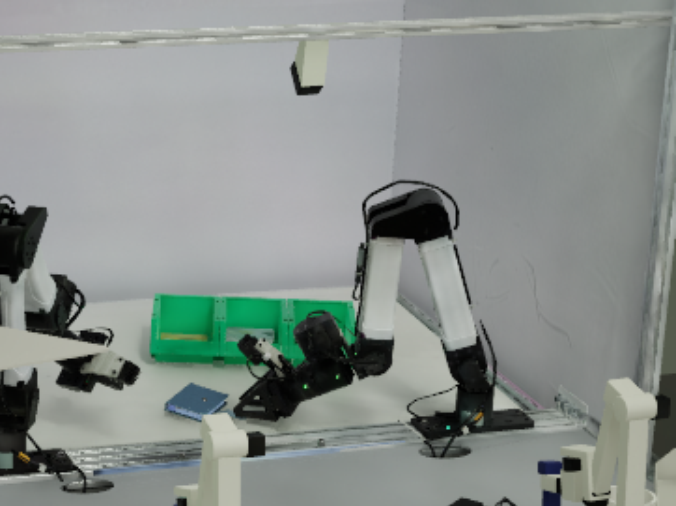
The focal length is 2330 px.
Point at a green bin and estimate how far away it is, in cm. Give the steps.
Location: (182, 320)
Endpoints: (151, 327), (219, 330)
Apparent size = √((219 − 151)² + (330 − 327)²) = 68 px
Actual size ≈ 12.2 cm
Depth = focal length × actual size / apparent size = 2330 × 12.2 / 68 = 418.0 cm
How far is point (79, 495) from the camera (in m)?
3.579
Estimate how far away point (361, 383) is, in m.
4.103
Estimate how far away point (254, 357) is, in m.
3.874
